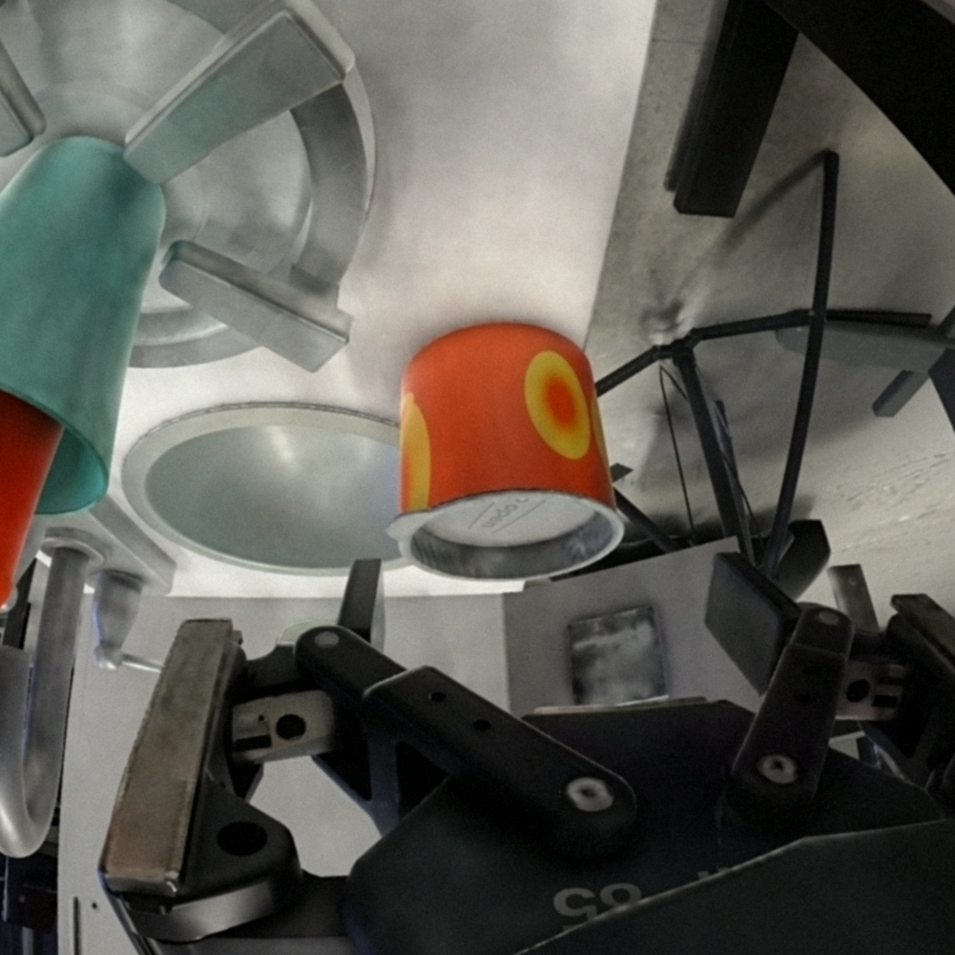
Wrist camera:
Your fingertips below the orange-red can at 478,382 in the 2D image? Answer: Yes.
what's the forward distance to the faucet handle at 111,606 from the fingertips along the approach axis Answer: 12.5 centimeters in the pointing direction.
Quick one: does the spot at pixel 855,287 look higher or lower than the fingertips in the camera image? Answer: The spot at pixel 855,287 is higher in the camera image.
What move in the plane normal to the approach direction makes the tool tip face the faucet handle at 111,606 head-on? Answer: Correction is 20.3 centimeters left and 8.0 centimeters down.
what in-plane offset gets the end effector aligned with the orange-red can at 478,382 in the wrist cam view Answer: Needs 1.6 centimeters left and 4.8 centimeters up to point at the orange-red can at 478,382.
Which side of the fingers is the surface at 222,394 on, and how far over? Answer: Roughly 10.1 centimeters left for the surface at 222,394.
